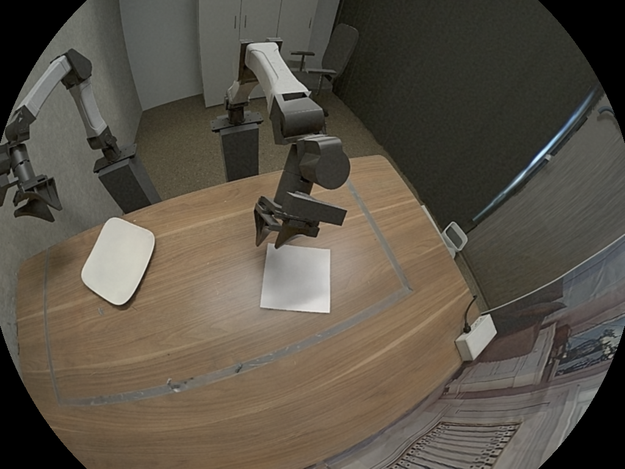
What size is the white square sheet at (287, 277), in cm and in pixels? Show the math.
Real size ≈ 15.2 cm
Edge pixels: (263, 275), (330, 282)
Size in the image = √((330 - 263)² + (282 - 275)²) = 67 px
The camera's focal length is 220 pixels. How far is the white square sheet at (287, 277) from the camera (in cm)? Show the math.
Distance from the camera = focal length · real size / size in the image = 220 · 15.2 / 67 = 49.9 cm
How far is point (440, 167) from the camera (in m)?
1.630
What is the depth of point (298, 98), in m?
0.325
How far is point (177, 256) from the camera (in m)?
0.468
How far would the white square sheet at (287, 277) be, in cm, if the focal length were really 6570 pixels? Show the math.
Distance from the camera = focal length · real size / size in the image = 6570 · 15.2 / 67 = 1490.5 cm
